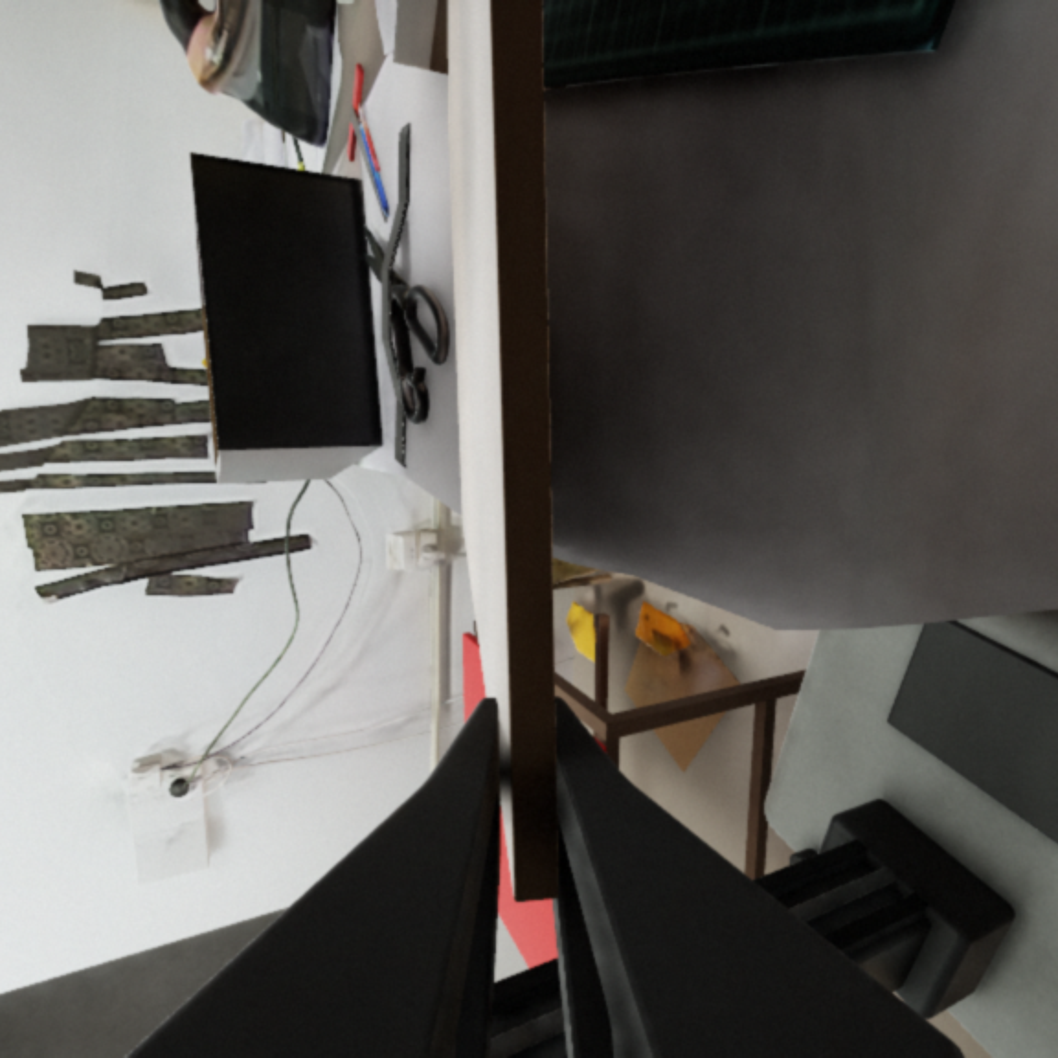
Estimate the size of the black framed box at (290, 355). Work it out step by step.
Physical span: about 35.8 cm
Endpoints: (275, 165), (300, 481)
Span in the image = sqrt((300 - 275)^2 + (481 - 165)^2) = 317 px
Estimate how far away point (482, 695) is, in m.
1.229
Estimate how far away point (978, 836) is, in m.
0.663
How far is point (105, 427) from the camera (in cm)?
126.3
